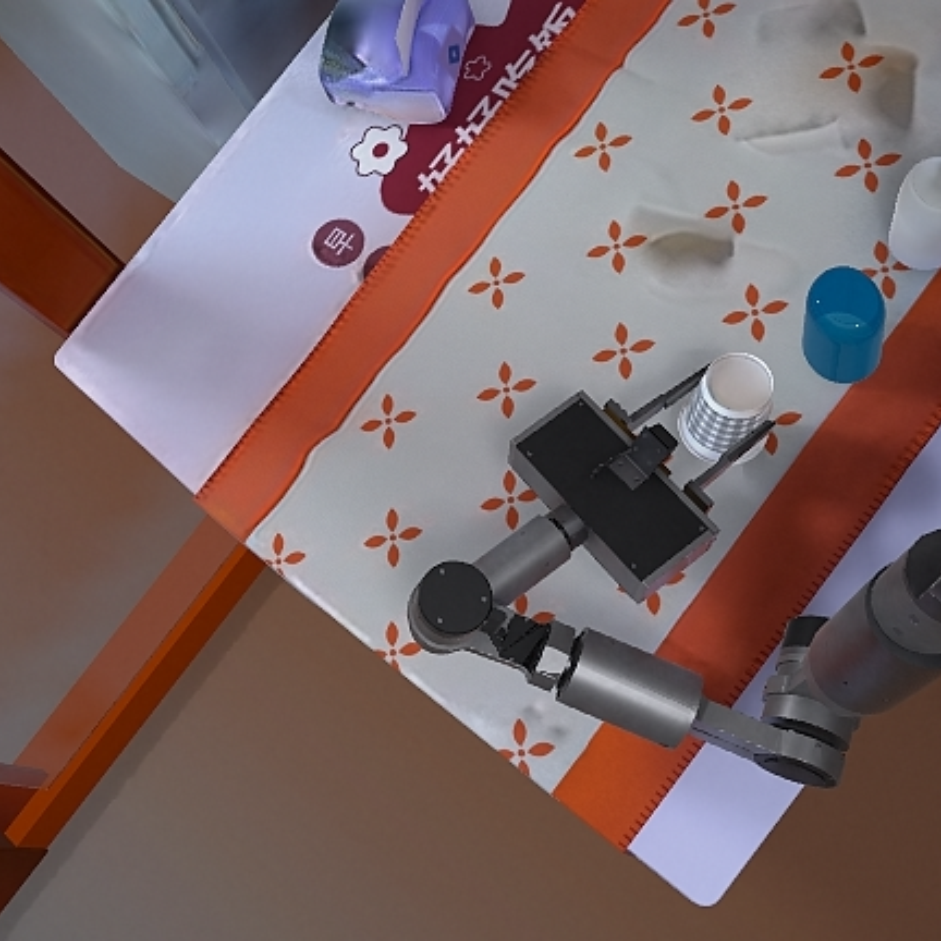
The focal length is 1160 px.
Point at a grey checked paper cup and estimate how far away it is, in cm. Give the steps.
Pixel: (709, 428)
Opposite edges: (697, 387), (757, 426)
Apparent span = √((757 - 697)² + (426 - 387)²) = 72 px
True span ≈ 5.7 cm
Depth = focal length · true span / apparent span = 1160 · 5.7 / 72 = 91.8 cm
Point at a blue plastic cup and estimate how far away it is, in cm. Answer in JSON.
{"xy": [852, 343], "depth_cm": 96.3}
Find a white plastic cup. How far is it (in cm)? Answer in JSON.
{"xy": [922, 236], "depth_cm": 99.8}
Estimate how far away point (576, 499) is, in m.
0.92
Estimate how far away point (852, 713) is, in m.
0.77
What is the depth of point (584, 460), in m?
0.94
